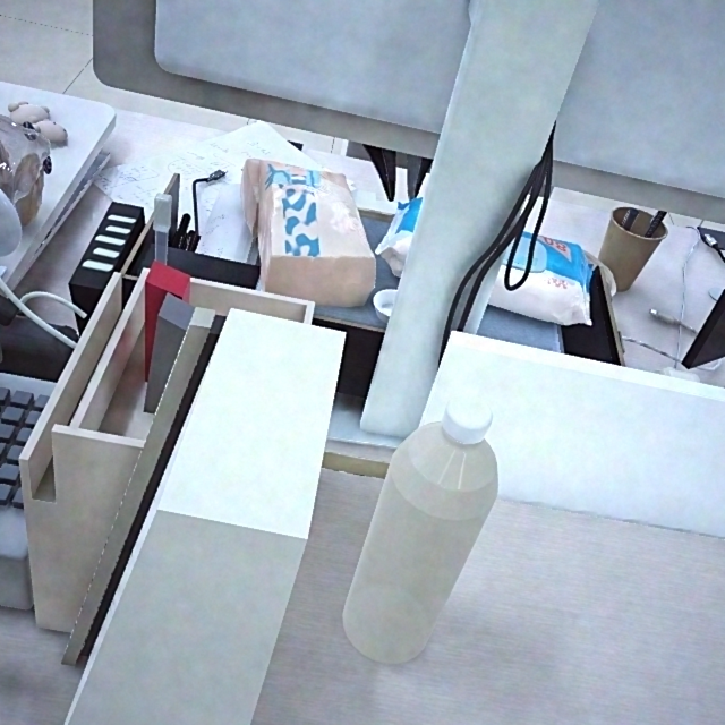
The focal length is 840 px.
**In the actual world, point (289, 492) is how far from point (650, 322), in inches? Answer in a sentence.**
The actual distance between point (289, 492) and point (650, 322) is close to 34.3 inches.

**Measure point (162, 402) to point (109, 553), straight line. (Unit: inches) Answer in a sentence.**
The distance separating point (162, 402) and point (109, 553) is roughly 5.5 inches.

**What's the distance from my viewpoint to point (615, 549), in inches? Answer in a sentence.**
Relative to the camera, point (615, 549) sits at a depth of 31.0 inches.

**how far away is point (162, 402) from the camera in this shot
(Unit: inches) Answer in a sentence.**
From where the picture was taken, point (162, 402) is about 17.0 inches away.

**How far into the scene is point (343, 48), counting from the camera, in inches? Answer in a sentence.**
Along the camera's viewing axis, point (343, 48) is 26.9 inches out.

